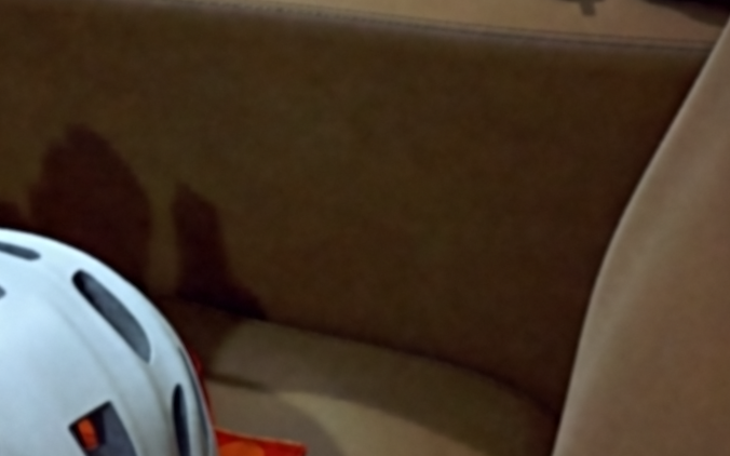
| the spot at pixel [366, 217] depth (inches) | 30 |
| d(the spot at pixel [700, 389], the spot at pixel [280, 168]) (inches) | 18 |
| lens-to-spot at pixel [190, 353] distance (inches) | 30 |
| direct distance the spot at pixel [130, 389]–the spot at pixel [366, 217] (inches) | 12 |
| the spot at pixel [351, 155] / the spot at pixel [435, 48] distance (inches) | 4 |
